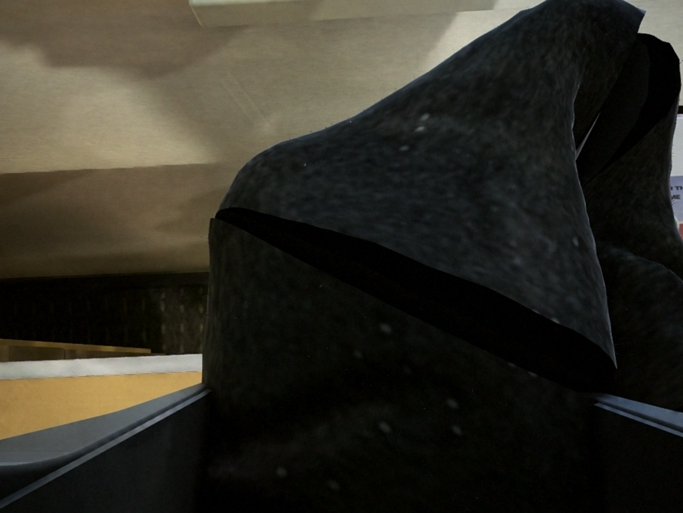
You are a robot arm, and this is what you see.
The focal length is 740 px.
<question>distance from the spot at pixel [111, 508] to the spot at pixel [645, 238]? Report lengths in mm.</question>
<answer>108 mm</answer>
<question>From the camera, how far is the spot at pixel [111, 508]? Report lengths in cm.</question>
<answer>7 cm</answer>
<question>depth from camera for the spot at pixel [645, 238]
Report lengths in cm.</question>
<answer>14 cm</answer>
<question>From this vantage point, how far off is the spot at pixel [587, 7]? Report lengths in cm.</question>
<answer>14 cm</answer>
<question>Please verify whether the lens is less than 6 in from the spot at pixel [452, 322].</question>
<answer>Yes</answer>
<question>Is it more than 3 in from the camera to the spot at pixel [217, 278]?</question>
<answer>Yes</answer>
